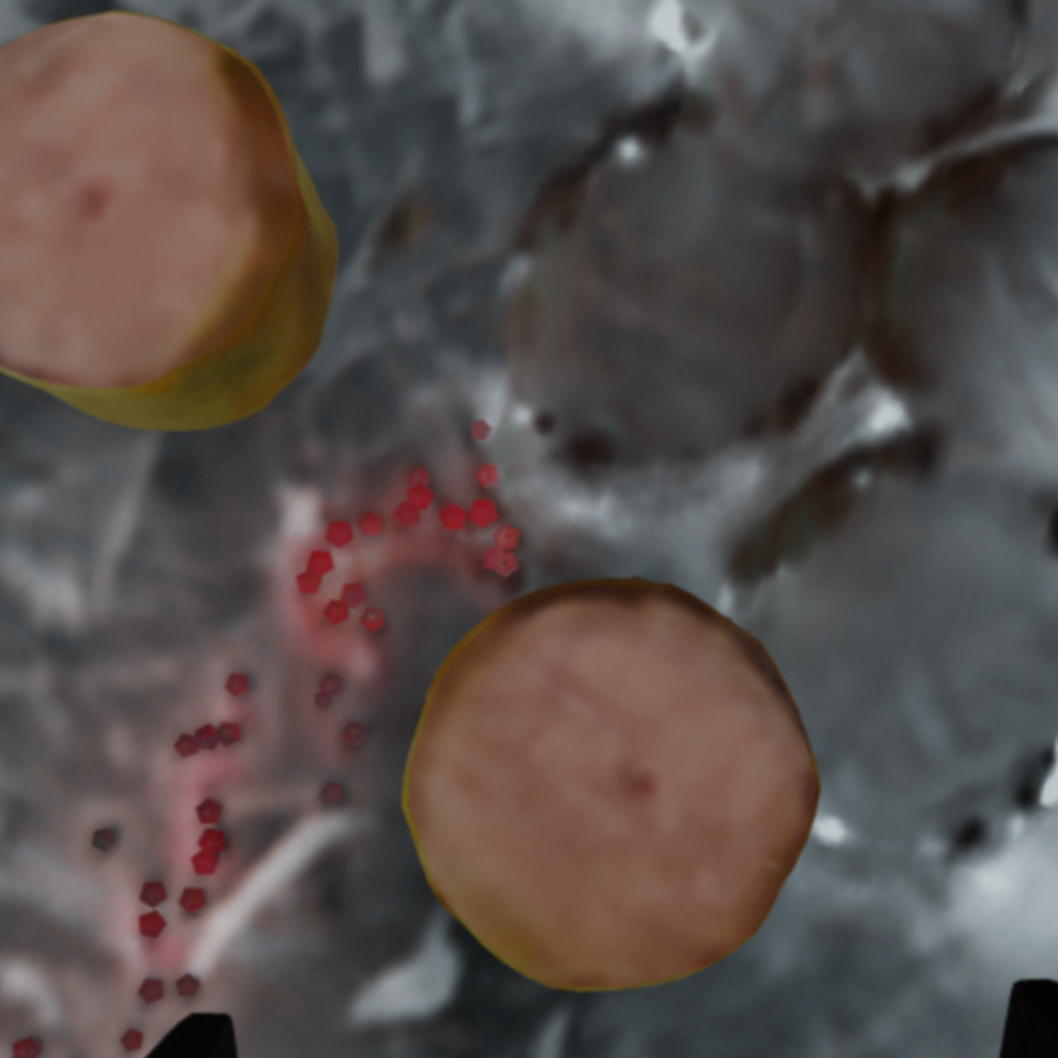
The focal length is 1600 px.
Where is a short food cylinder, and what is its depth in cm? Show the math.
Position in the image: (683, 781)
Edges: (538, 590), (679, 978)
Apparent size = √((679 - 538)² + (978 - 590)²) = 413 px
True size ≈ 3.8 cm
Depth = focal length × true size / apparent size = 1600 × 3.8 / 413 = 14.7 cm
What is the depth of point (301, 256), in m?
0.154
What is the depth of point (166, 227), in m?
0.149
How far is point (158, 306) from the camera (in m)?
0.149
